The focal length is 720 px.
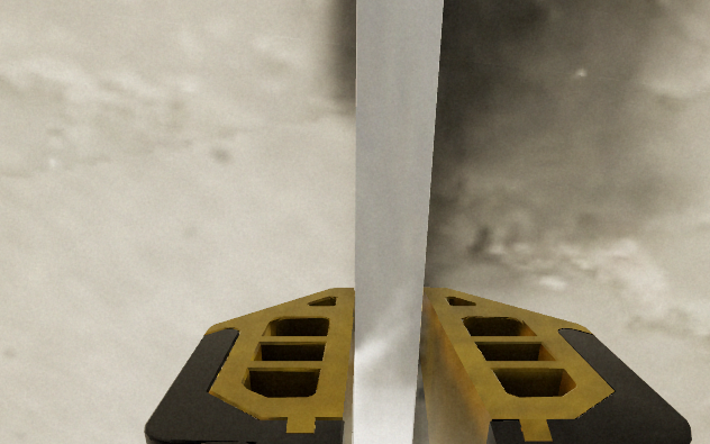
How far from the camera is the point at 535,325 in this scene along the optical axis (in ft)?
0.421

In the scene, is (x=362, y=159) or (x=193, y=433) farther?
(x=362, y=159)

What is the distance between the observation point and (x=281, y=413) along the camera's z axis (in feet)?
0.312

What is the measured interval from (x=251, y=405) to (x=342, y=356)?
21mm

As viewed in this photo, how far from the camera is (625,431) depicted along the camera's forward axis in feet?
0.303

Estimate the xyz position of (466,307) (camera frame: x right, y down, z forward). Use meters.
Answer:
(0.021, 0.016, 0.138)

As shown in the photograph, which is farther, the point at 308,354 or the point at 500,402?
the point at 308,354

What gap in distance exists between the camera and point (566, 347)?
0.118m

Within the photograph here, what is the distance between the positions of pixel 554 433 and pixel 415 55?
64 mm

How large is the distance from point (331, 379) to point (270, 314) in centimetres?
3.1

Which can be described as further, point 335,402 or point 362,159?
point 362,159

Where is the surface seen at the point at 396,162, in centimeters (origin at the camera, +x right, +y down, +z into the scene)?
(0.8, -1.1, 13.3)

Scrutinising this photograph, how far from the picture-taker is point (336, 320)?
0.428 feet

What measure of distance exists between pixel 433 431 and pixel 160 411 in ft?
0.210

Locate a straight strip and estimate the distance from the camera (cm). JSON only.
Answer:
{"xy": [390, 137], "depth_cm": 13.0}

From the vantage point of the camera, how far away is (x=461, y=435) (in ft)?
0.375

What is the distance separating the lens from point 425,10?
11.7 centimetres

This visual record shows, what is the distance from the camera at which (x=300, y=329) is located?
0.134m
